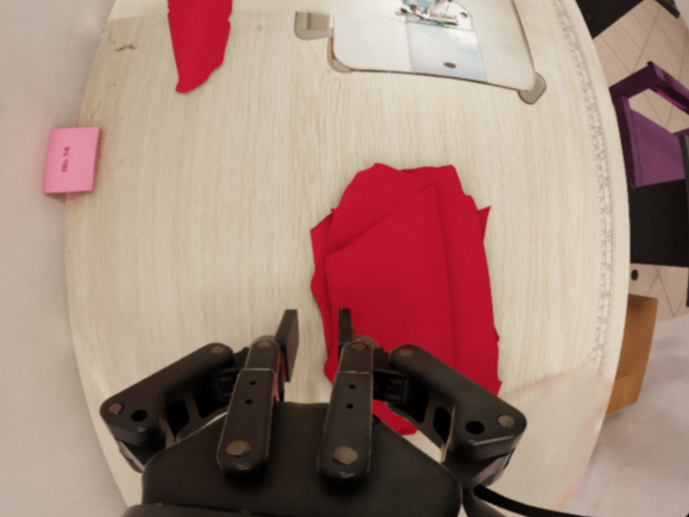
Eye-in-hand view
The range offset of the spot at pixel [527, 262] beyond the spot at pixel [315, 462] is 14.3cm.
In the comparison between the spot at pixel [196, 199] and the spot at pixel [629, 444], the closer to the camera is the spot at pixel [196, 199].
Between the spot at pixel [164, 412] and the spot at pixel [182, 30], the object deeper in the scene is the spot at pixel [182, 30].
